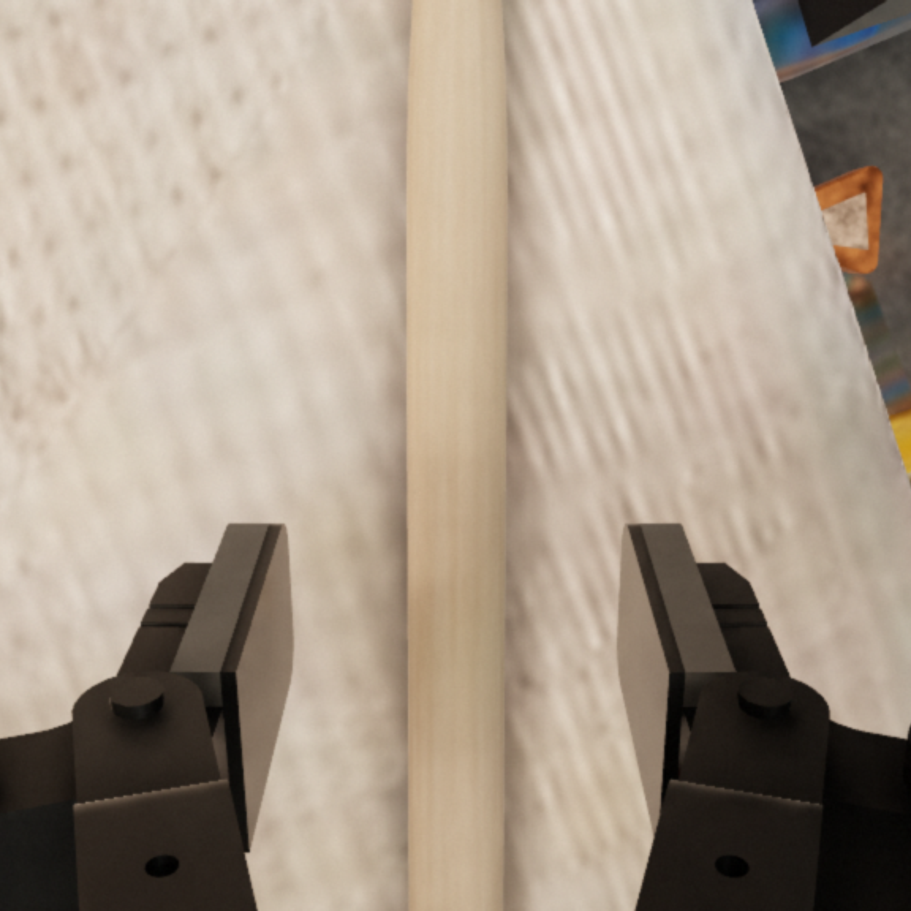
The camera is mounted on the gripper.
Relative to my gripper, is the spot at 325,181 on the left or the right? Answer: Left
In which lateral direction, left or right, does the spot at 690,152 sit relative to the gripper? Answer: Right
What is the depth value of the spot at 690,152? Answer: 24.2 cm
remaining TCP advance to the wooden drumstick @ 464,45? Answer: 8.1 cm
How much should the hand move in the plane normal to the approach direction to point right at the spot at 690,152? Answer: 4.0 cm right; 3.8 cm up
